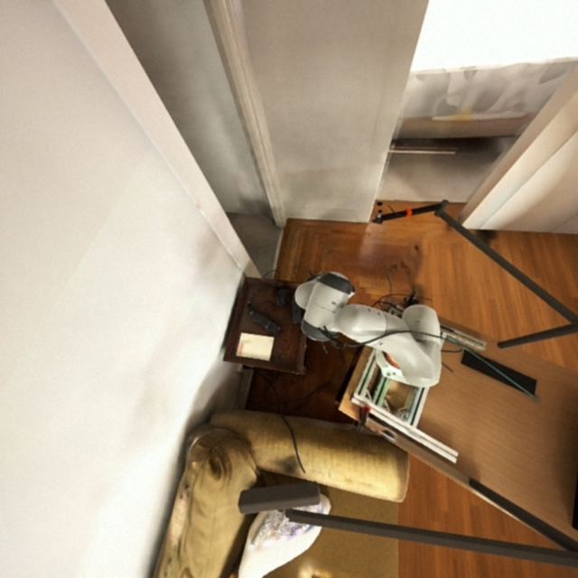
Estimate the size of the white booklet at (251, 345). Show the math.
Real size ~ 18.4 cm
Endpoints: (239, 343), (271, 349)
Size in the image = sqrt((271 - 239)**2 + (349 - 343)**2) = 33 px
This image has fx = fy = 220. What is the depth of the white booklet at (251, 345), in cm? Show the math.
Depth = focal length * real size / size in the image = 220 * 18.4 / 33 = 122.7 cm
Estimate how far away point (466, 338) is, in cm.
101.1
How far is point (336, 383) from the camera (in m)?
1.689
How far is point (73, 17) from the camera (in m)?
0.453
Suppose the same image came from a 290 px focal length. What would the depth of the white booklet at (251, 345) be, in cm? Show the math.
Depth = focal length * real size / size in the image = 290 * 18.4 / 33 = 161.7 cm
